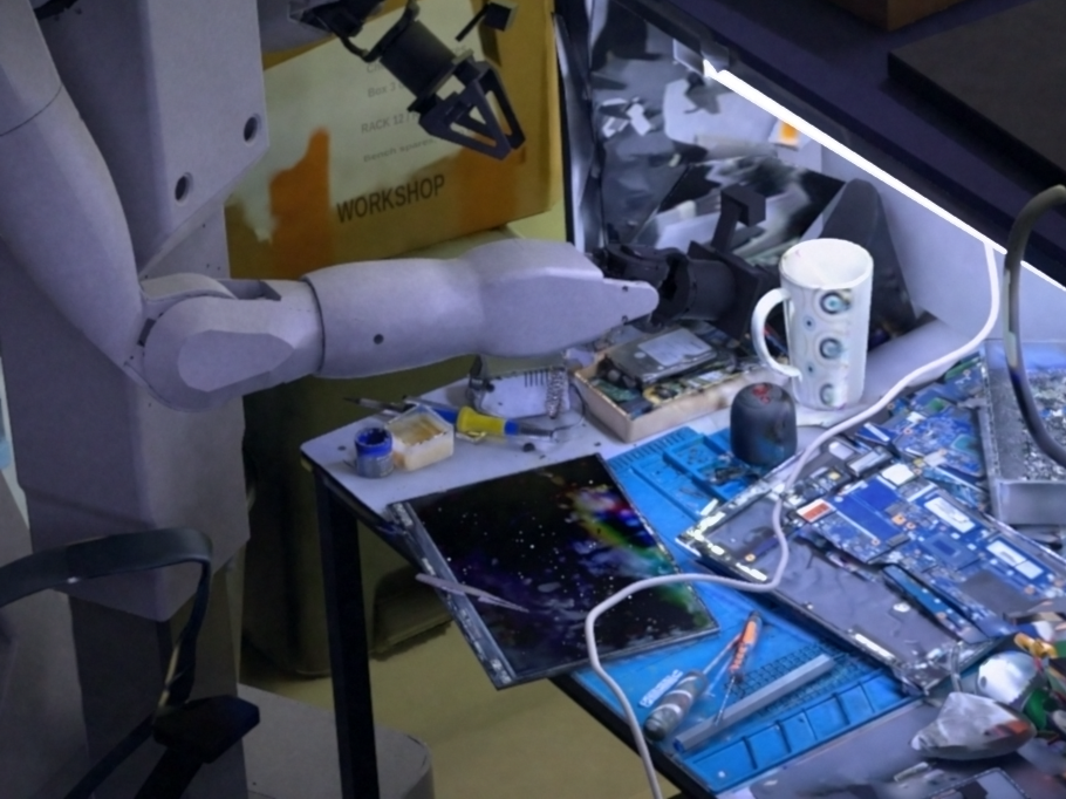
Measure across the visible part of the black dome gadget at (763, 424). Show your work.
Actual size ≈ 8.2 cm
Opposite edges: (763, 381), (763, 467)
Apparent size = 467 - 381 = 86 px
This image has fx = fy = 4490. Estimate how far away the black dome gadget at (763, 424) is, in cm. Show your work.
Distance from the camera = focal length * actual size / apparent size = 4490 * 8.2 / 86 = 428.1 cm
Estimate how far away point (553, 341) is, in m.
4.211
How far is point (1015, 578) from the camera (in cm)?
404.5
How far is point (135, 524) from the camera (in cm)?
435.1
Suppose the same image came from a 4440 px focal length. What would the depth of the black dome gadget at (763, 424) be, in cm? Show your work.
Distance from the camera = focal length * actual size / apparent size = 4440 * 8.2 / 86 = 423.3 cm
